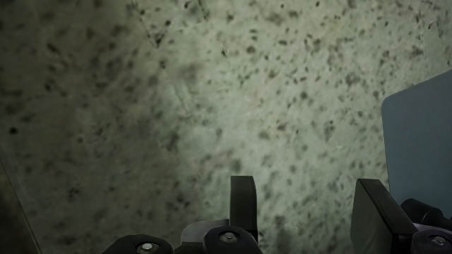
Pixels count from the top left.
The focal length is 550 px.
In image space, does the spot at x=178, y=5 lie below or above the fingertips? above
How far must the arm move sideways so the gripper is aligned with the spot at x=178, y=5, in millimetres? 41 millimetres left
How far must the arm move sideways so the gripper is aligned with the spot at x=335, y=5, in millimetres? 30 millimetres right
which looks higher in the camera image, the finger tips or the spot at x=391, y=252 the finger tips
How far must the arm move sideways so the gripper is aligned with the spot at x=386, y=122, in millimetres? 63 millimetres right
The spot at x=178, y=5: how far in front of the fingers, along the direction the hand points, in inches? 2.7 inches
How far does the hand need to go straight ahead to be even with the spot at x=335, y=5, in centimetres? 10.3 centimetres
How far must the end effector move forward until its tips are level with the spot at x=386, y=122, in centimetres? 11.3 centimetres
